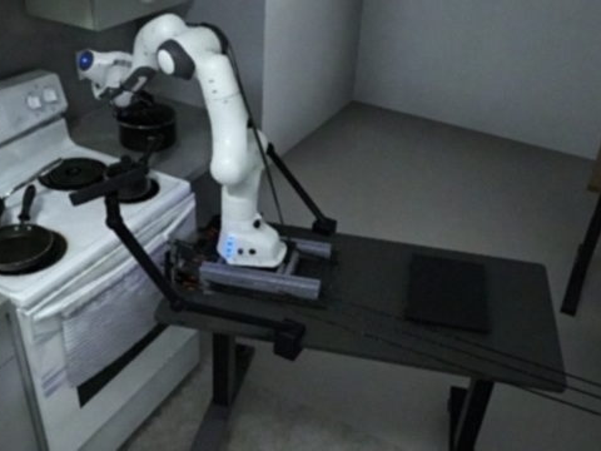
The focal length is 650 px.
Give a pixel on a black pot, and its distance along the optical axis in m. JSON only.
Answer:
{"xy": [132, 142], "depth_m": 2.404}

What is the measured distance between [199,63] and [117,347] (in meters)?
0.93

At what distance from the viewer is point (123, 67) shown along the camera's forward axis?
209.4 cm

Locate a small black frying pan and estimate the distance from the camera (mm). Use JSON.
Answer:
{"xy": [19, 241], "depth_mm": 1909}

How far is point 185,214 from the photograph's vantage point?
2226 millimetres

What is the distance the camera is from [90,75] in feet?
6.94

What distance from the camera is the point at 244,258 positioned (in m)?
2.06

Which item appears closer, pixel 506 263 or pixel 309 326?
pixel 309 326

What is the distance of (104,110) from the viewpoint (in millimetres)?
2737

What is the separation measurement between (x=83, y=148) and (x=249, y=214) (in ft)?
2.71

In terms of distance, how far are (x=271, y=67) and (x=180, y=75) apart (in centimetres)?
224.8

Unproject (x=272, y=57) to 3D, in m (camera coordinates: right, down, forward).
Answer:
(-0.170, -1.019, 3.958)

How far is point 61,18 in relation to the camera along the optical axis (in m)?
2.21

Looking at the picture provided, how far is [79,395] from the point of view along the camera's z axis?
6.684ft

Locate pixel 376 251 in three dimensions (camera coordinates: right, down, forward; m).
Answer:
(0.264, 0.089, 2.280)

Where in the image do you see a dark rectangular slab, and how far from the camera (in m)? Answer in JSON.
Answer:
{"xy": [456, 298], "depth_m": 2.045}

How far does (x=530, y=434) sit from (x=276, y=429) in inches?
39.72

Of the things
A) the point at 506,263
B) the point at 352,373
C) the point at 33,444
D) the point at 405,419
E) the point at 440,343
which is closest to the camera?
the point at 440,343

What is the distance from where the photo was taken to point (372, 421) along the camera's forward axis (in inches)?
102.46

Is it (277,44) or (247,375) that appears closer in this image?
(247,375)
